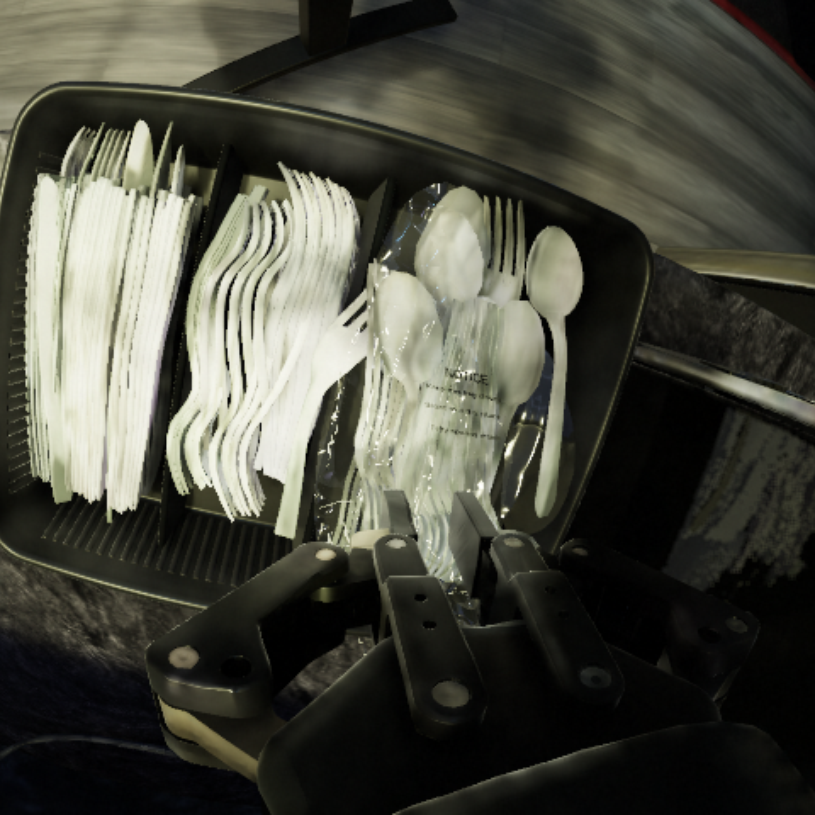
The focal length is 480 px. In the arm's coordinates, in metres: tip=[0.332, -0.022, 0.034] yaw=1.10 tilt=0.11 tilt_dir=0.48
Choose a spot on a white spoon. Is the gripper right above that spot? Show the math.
White spoon: pixel (554, 289)
Going straight down, the gripper lands at: (404, 468)
Error right in the picture ≈ 0.077 m
Error up in the picture ≈ 0.081 m
Picture right, in the arm's axes = (cos(yaw), sin(yaw)) = (cos(1.10), sin(1.10)) = (0.454, 0.891)
Picture up, in the arm's axes = (-sin(yaw), cos(yaw)) = (-0.891, 0.454)
Move = error right × picture right + error up × picture up = 0.077 × (0.454, 0.891) + 0.081 × (-0.891, 0.454) = (-0.037, 0.105) m
Target = tip + move = (0.332, -0.022) + (-0.037, 0.105) = (0.295, 0.083) m
Length of the move = √((-0.037)² + 0.105²) = 0.111 m
Lined up (within 0.02 m)? 0.111 ≥ 0.02, so no
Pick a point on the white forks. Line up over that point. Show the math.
White forks: pixel (316, 233)
Going straight down, the gripper lands at: (404, 468)
Error right in the picture ≈ -0.038 m
Error up in the picture ≈ 0.099 m
Picture right, in the arm's axes = (cos(yaw), sin(yaw)) = (cos(1.10), sin(1.10)) = (0.454, 0.891)
Picture up, in the arm's axes = (-sin(yaw), cos(yaw)) = (-0.891, 0.454)
Move = error right × picture right + error up × picture up = -0.038 × (0.454, 0.891) + 0.099 × (-0.891, 0.454) = (-0.105, 0.011) m
Target = tip + move = (0.332, -0.022) + (-0.105, 0.011) = (0.227, -0.011) m
Length of the move = √((-0.105)² + 0.011²) = 0.106 m
Lined up already (within 0.02 m)? 0.106 ≥ 0.02, so no
